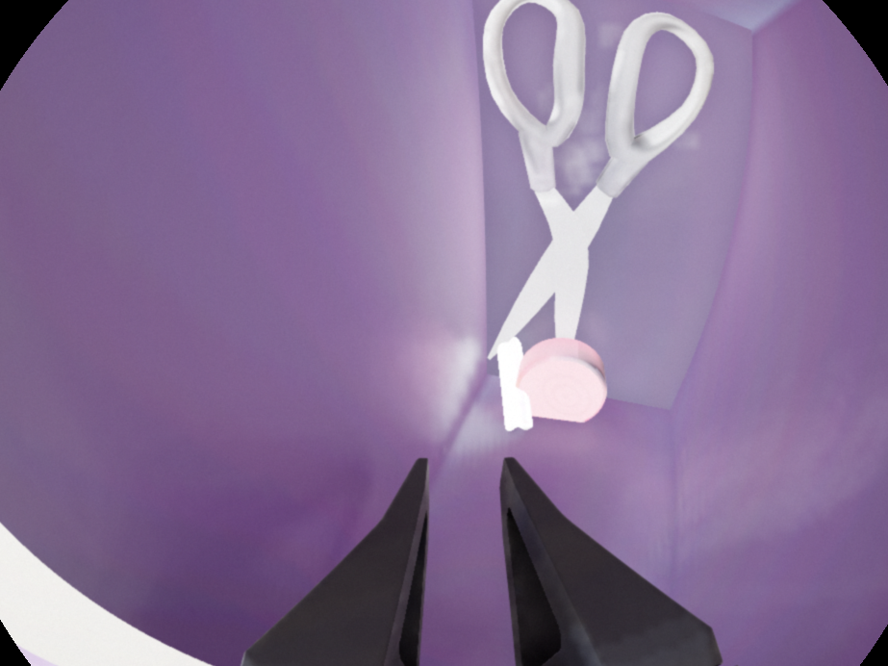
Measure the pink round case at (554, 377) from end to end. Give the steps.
Physical size ≈ 4.4 cm
Edges: (517, 373), (606, 384)
Size in pixels = √((606 − 517)² + (384 − 373)²) = 90 px
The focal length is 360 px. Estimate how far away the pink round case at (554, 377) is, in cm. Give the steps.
Depth = focal length × physical size / size in pixels = 360 × 4.4 / 90 = 17.6 cm
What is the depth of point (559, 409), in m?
0.176
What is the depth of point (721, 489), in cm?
9.1
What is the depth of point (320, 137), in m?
0.059
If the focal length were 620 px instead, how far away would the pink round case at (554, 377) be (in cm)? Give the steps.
Depth = focal length × physical size / size in pixels = 620 × 4.4 / 90 = 30.3 cm
